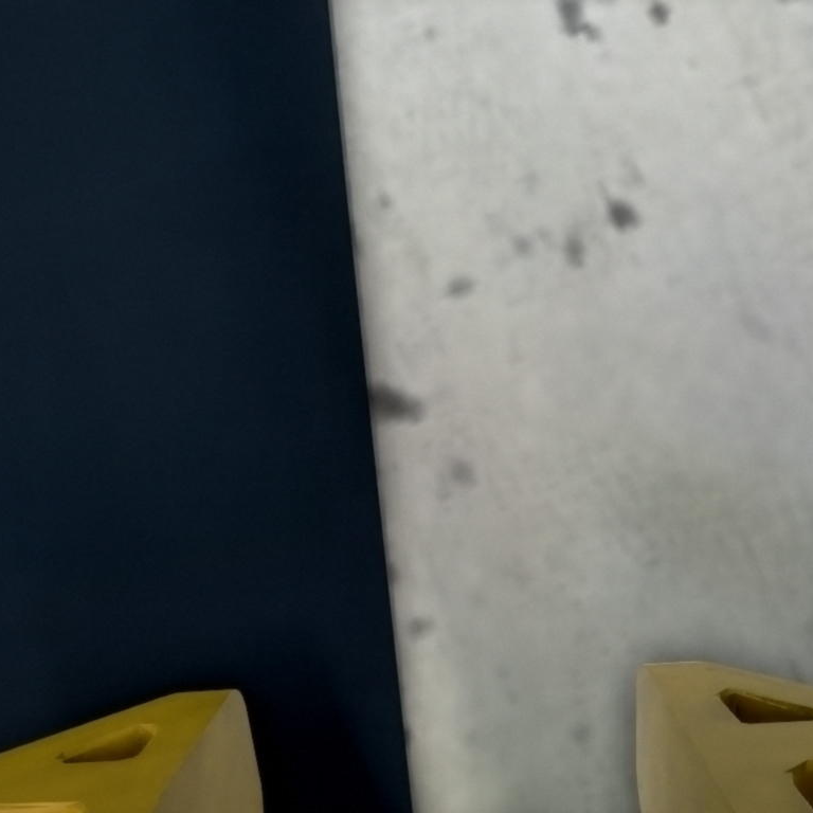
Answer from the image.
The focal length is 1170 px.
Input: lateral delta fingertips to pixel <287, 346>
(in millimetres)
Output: Left by 15 millimetres
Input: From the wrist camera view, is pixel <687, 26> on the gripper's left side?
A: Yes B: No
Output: B
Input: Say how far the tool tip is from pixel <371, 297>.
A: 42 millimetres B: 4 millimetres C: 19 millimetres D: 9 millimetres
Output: A
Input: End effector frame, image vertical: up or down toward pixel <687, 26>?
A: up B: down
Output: A
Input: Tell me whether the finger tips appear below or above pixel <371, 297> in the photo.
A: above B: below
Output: B
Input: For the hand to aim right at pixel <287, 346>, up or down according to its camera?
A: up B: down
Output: A
